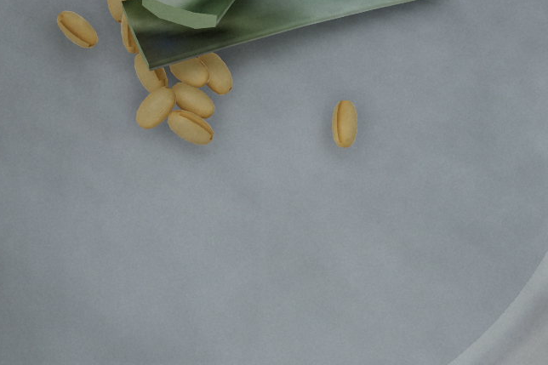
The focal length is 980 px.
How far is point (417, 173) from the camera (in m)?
0.273
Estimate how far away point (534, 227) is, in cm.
27.0
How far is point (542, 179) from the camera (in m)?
0.274
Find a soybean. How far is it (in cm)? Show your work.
Position in the image: (161, 102)
Edges: (139, 126), (171, 89)
Span in the image = sqrt((171 - 139)^2 + (126 - 89)^2) = 49 px
Actual span ≈ 1.4 cm
Depth = focal length * actual span / span in the image = 980 * 1.4 / 49 = 28.0 cm
